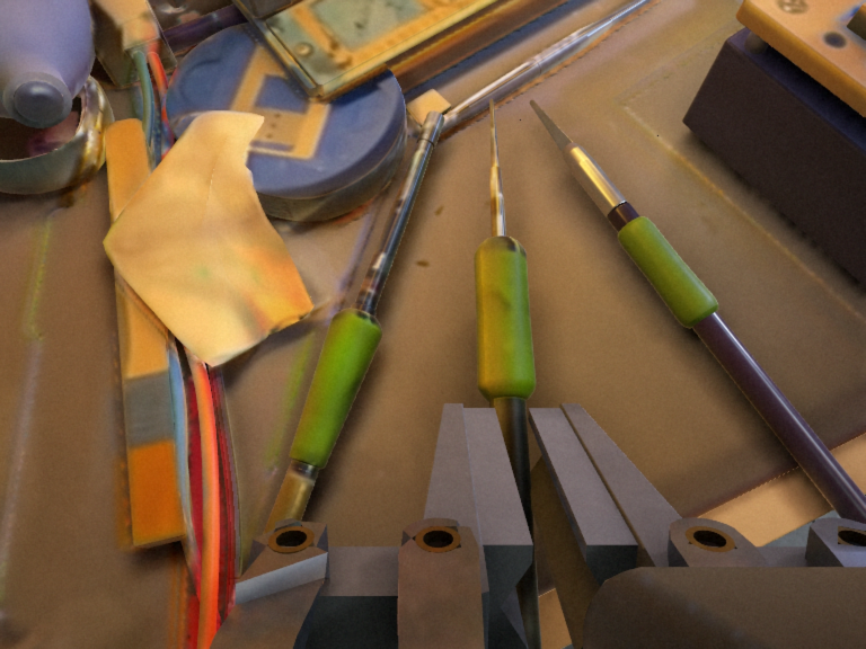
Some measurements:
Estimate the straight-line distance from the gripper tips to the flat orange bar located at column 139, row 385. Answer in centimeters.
9.9 cm.
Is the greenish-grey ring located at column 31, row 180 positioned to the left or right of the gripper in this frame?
Left.
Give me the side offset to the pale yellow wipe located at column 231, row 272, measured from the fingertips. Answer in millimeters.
74 mm to the left.
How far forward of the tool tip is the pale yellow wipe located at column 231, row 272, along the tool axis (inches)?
1.3 in.
